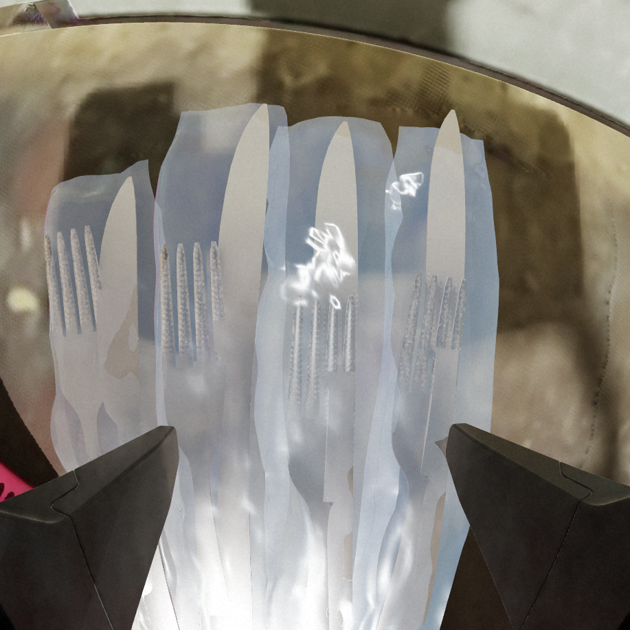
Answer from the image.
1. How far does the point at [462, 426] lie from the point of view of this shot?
10.5 centimeters
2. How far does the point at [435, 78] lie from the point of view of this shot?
15.1 centimeters
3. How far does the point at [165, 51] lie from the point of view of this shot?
14.2 centimeters
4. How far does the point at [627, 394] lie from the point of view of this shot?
14.9 centimeters
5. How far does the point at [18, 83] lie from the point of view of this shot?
13.6 centimeters
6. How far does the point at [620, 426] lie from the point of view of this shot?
14.8 centimeters
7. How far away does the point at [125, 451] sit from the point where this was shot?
8.2 centimeters
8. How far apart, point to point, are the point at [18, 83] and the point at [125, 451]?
16.4 centimeters
